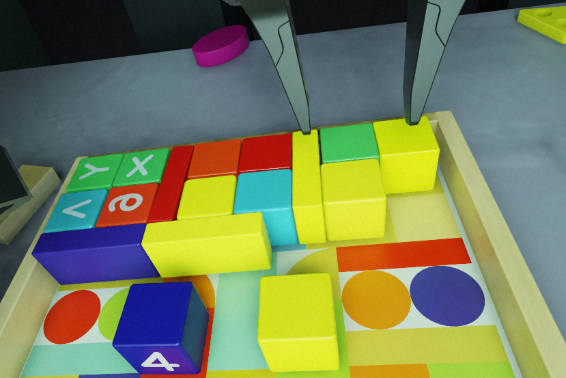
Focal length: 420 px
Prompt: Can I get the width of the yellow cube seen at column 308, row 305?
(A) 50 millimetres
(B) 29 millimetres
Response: B

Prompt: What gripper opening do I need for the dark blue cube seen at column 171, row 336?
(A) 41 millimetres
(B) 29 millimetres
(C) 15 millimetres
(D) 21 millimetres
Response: A

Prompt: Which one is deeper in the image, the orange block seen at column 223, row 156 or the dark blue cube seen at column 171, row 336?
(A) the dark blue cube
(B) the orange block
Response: B

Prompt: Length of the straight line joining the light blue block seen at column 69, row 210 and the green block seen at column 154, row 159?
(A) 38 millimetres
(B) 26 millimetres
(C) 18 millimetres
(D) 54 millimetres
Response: D

